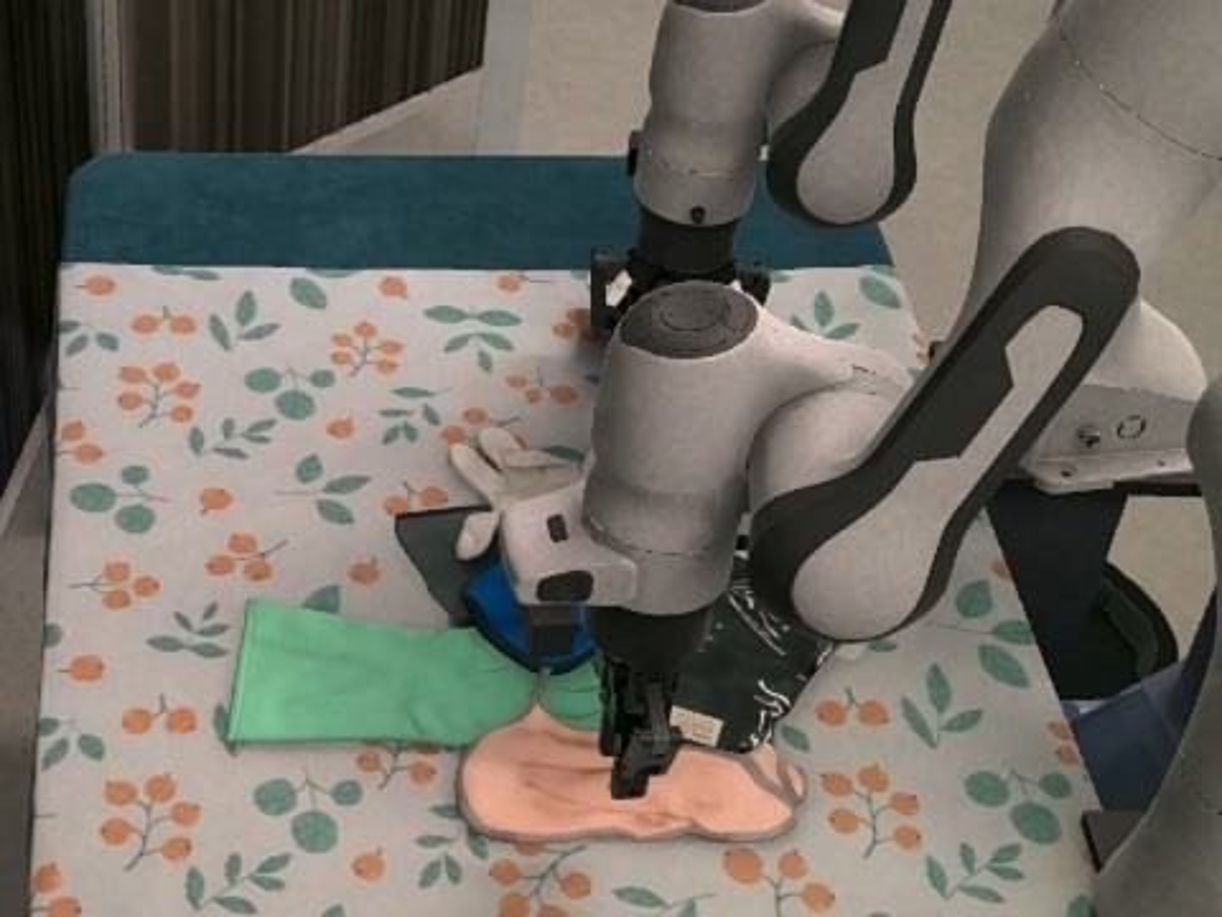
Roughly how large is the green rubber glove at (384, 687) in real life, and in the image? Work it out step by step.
Physical size ≈ 19.7 cm
Opposite edges: (237, 668), (526, 706)
Apparent size = √((526 - 237)² + (706 - 668)²) = 291 px
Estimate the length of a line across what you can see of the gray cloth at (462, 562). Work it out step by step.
Physical size ≈ 5.7 cm
Opposite edges: (412, 562), (491, 562)
Apparent size = 491 - 412 = 79 px
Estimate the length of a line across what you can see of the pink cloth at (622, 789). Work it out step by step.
Physical size ≈ 19.9 cm
Opposite edges: (476, 738), (768, 840)
Apparent size = √((768 - 476)² + (840 - 738)²) = 309 px
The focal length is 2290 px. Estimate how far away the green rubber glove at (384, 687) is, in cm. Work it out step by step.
Distance from the camera = focal length × physical size / apparent size = 2290 × 19.7 / 291 = 155.0 cm
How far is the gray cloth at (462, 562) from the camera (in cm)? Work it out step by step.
Distance from the camera = focal length × physical size / apparent size = 2290 × 5.7 / 79 = 165.2 cm
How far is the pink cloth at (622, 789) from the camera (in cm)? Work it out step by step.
Distance from the camera = focal length × physical size / apparent size = 2290 × 19.9 / 309 = 147.5 cm
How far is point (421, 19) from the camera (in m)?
3.087
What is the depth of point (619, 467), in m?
1.221
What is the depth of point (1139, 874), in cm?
139.9
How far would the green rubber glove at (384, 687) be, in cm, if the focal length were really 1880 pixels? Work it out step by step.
Distance from the camera = focal length × physical size / apparent size = 1880 × 19.7 / 291 = 127.3 cm
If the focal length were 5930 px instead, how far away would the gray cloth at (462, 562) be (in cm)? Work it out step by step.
Distance from the camera = focal length × physical size / apparent size = 5930 × 5.7 / 79 = 427.9 cm
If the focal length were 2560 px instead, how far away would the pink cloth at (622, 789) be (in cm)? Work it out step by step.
Distance from the camera = focal length × physical size / apparent size = 2560 × 19.9 / 309 = 164.9 cm
